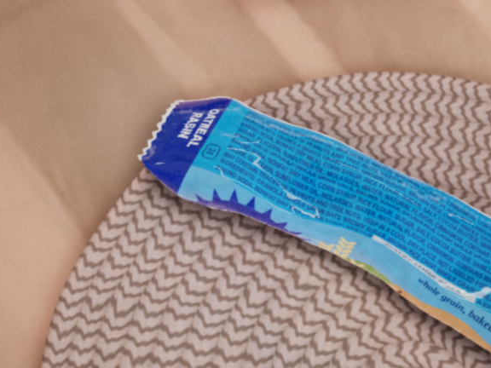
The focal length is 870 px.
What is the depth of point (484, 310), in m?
0.226
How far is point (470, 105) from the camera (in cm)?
26.4
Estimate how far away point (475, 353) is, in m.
0.239
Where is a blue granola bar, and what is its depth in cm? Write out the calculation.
Location: (460, 243)
Opposite edges: (356, 265), (400, 172)
Span in the image = √((400 - 356)² + (265 - 172)²) = 103 px
Actual span ≈ 2.8 cm
Distance = focal length · actual span / span in the image = 870 · 2.8 / 103 = 23.7 cm
